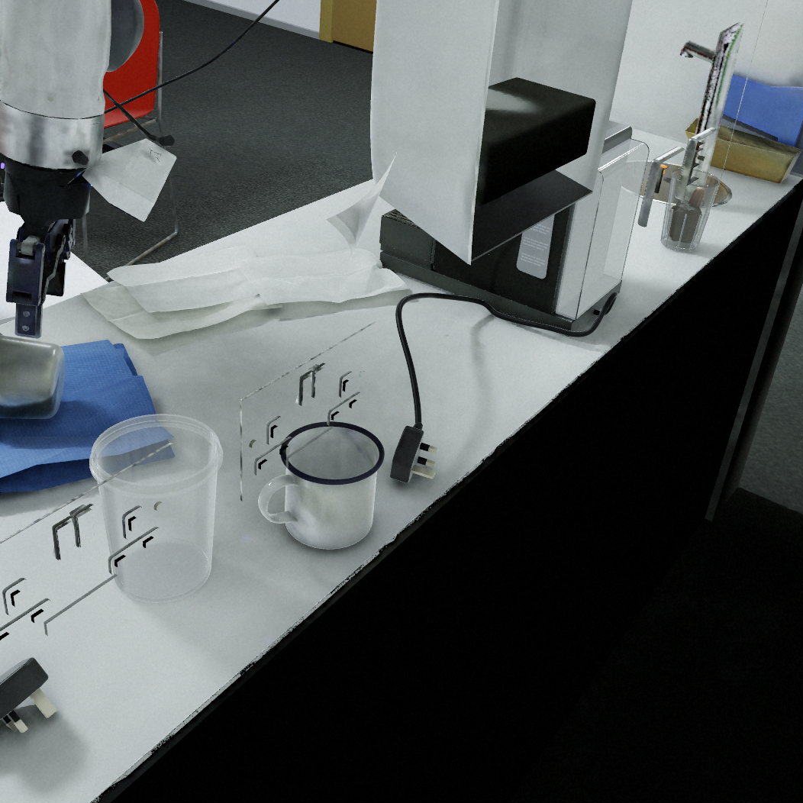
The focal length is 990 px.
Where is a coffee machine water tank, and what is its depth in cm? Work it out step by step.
Location: (621, 174)
Endpoints: (582, 313), (619, 143)
Span in pixels = sqrt((619 - 582)**2 + (313 - 143)**2) = 174 px
Actual span ~ 22.5 cm
Depth = focal length * actual span / span in pixels = 990 * 22.5 / 174 = 128.0 cm
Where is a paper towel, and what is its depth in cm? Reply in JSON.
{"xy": [172, 285], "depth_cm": 127.3}
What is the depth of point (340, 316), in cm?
127.8
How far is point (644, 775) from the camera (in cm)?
180.3
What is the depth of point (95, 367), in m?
1.082
